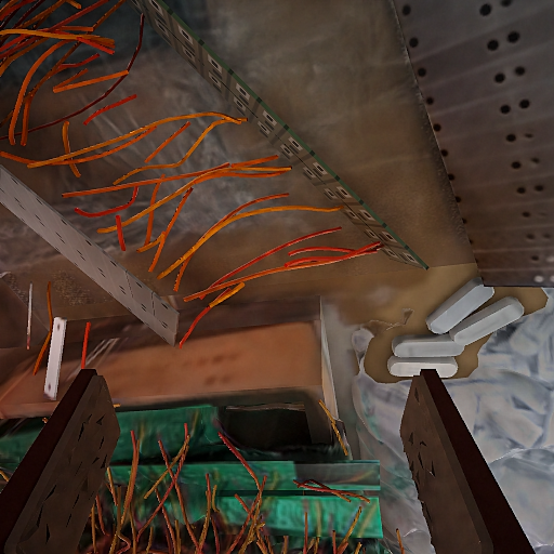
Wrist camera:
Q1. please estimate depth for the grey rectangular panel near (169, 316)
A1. 20.0 cm

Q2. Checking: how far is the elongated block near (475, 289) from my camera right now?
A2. 29.9 cm

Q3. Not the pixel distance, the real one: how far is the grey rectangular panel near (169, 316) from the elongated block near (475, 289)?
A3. 22.5 cm

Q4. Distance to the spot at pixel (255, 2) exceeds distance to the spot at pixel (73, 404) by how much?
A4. 13.7 cm

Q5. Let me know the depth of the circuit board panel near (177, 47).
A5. 21.7 cm

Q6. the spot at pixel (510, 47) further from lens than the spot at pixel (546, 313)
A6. no

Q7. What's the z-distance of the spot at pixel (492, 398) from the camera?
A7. 33.8 cm

